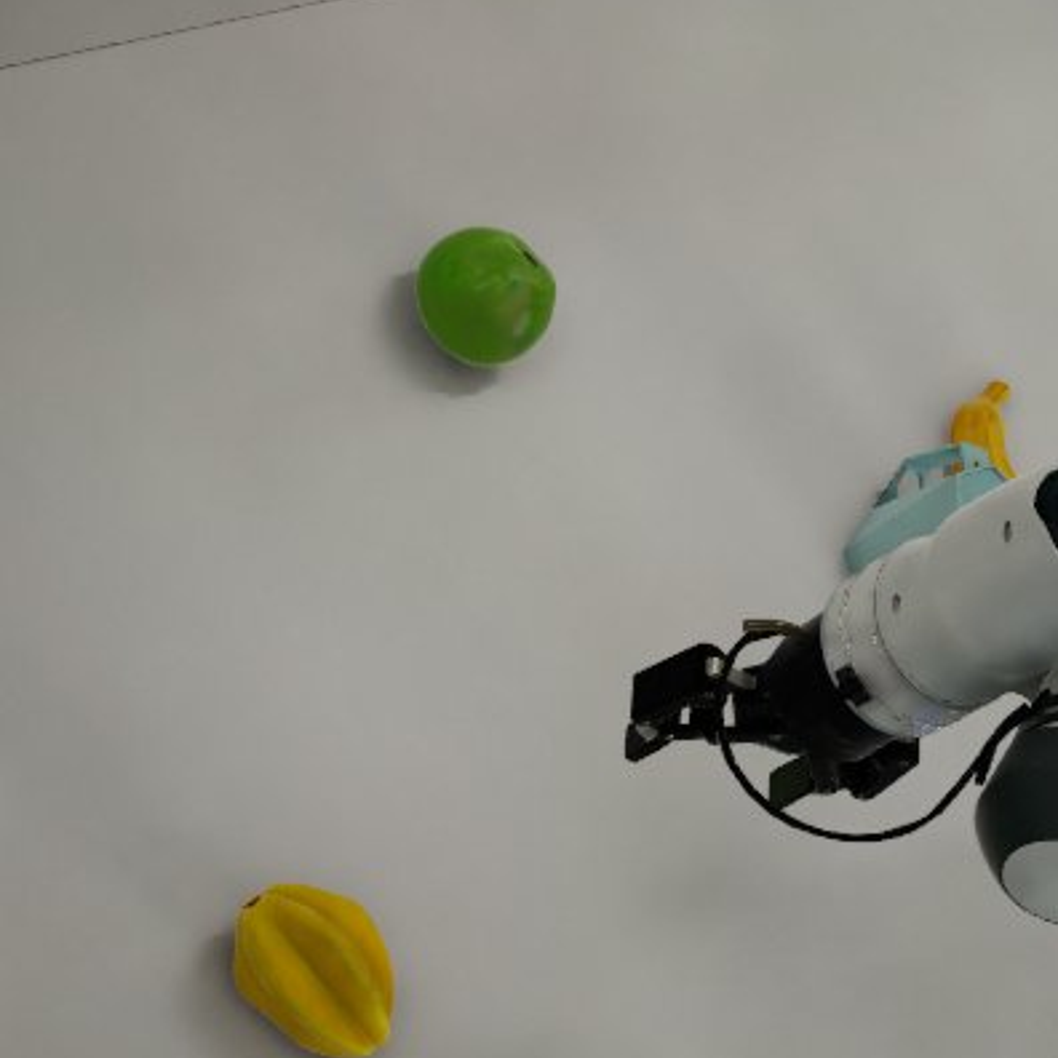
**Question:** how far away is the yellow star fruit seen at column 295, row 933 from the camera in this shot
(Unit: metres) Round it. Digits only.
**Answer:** 2.0

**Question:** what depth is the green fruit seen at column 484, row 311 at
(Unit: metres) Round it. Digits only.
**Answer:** 2.2

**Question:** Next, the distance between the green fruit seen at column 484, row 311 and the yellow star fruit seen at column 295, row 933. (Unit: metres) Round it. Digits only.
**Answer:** 0.4

